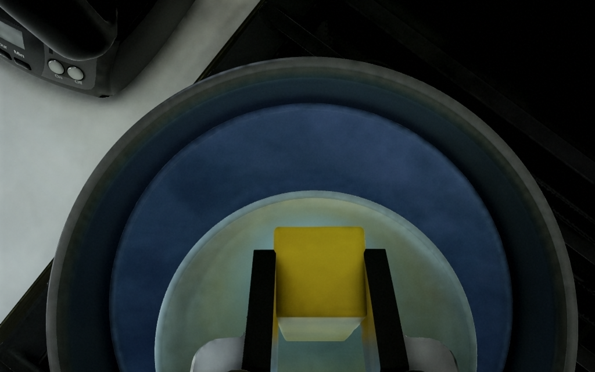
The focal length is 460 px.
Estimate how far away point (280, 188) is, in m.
0.256
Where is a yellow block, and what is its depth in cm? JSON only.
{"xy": [337, 305], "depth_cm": 12.6}
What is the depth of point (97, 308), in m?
0.191
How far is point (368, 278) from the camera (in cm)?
12.4
